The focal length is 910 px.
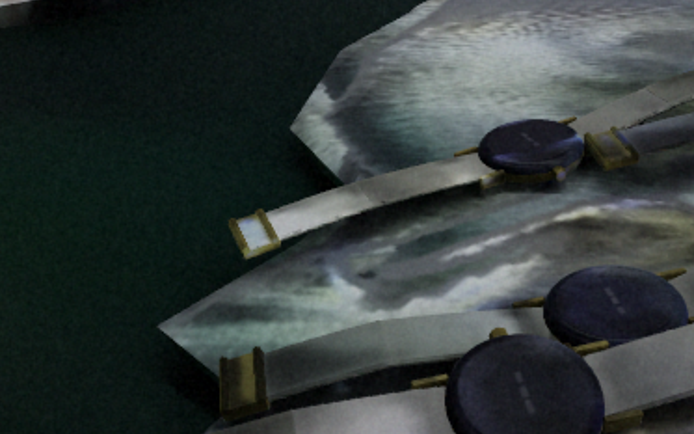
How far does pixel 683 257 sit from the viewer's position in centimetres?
25.6

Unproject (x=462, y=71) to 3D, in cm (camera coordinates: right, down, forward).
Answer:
(4.9, -6.2, 38.8)

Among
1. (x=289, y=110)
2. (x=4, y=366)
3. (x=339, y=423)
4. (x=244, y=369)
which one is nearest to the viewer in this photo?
(x=339, y=423)

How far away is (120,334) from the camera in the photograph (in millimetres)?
292

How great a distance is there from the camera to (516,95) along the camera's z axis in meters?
0.361

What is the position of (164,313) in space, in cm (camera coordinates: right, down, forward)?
(-5.9, 3.1, 29.8)

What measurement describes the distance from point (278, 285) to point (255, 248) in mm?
14

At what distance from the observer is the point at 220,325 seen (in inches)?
10.30

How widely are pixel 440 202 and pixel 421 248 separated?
2.7cm

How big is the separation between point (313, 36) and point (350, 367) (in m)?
0.307

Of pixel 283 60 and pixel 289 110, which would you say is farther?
pixel 283 60

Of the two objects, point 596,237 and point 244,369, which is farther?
point 596,237

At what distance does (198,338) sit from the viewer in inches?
10.18

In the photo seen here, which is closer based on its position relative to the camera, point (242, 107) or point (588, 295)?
point (588, 295)

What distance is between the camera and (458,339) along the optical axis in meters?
0.225

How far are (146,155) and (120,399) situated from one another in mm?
157

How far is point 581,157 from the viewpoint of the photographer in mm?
301

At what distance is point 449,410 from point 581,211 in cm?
10.5

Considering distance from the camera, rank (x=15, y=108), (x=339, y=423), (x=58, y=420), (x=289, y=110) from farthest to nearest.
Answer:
1. (x=15, y=108)
2. (x=289, y=110)
3. (x=58, y=420)
4. (x=339, y=423)

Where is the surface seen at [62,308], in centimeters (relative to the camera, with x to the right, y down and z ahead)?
(-9.5, 3.0, 30.9)

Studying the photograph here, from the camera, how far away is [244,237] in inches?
11.17

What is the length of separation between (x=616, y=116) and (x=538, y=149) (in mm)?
35

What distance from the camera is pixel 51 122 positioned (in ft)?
1.461
